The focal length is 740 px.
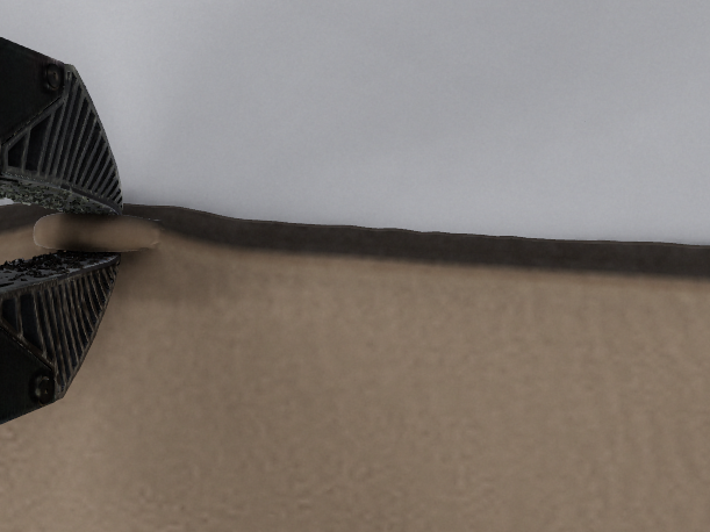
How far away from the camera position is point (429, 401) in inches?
7.46

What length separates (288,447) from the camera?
194 millimetres

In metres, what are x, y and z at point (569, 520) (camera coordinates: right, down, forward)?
(0.054, 0.063, 0.186)

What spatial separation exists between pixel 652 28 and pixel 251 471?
158 mm

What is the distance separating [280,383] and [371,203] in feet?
0.177

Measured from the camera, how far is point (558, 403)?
0.612ft

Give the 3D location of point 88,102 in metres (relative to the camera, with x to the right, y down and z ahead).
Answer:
(-0.060, -0.037, 0.167)

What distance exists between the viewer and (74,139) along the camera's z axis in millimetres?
163

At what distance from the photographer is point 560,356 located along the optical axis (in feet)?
0.613

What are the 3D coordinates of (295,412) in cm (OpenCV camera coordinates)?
(-1.5, 3.8, 19.3)

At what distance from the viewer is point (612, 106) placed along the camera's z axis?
196 mm

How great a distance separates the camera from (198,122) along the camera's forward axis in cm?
21.0

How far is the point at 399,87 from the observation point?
0.203m

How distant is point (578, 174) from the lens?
197 millimetres
